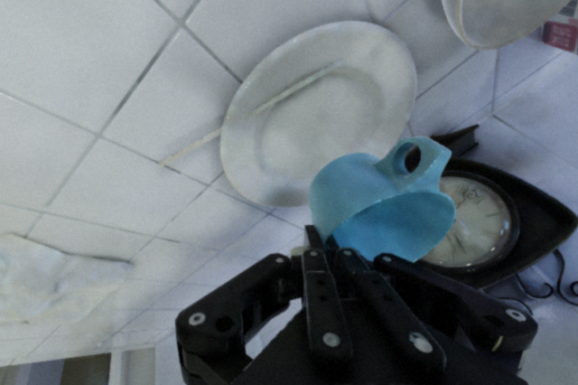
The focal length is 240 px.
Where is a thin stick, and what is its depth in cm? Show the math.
Position in the image: (272, 99)
Edges: (246, 116), (343, 60)
Size in pixels = √((343 - 246)² + (116 - 60)²) = 112 px
Real size ≈ 9.1 cm
Depth = focal length · real size / size in pixels = 240 · 9.1 / 112 = 19.5 cm
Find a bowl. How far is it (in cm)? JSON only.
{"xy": [497, 8], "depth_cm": 19.1}
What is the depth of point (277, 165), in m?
0.28
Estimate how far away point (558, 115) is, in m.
0.31
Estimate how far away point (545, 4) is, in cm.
18.0
